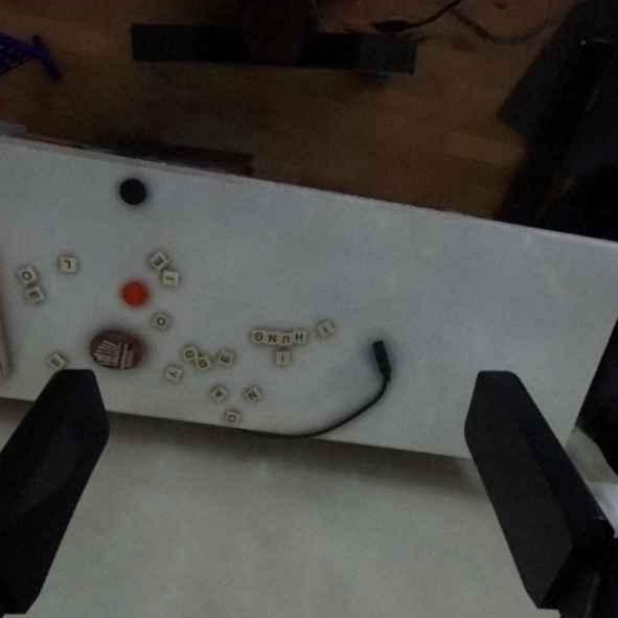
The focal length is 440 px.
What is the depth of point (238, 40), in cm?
94.2
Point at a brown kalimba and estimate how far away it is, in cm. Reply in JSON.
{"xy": [106, 355], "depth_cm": 59.9}
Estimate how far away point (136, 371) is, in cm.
63.5
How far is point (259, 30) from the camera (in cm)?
71.9
